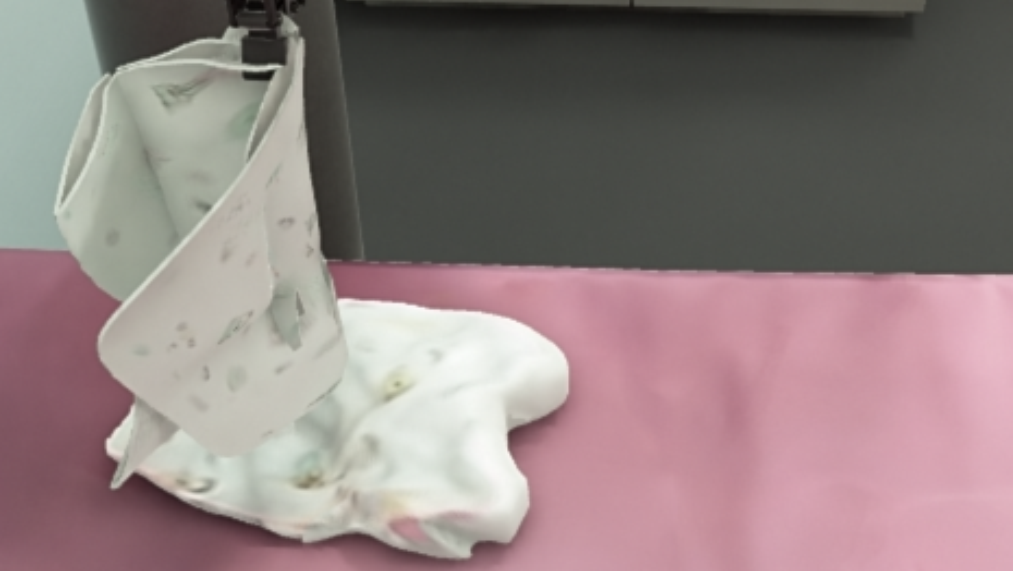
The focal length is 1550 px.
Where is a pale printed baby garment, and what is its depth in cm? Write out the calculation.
Location: (227, 367)
Edge pixels: (85, 274), (317, 225)
Size in pixels = sqrt((317 - 85)^2 + (274 - 225)^2) = 237 px
Real size: about 10.1 cm
Distance from the camera = focal length * real size / size in pixels = 1550 * 10.1 / 237 = 66.1 cm
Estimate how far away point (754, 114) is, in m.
2.247
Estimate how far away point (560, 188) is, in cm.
211.7
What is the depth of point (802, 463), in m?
0.796
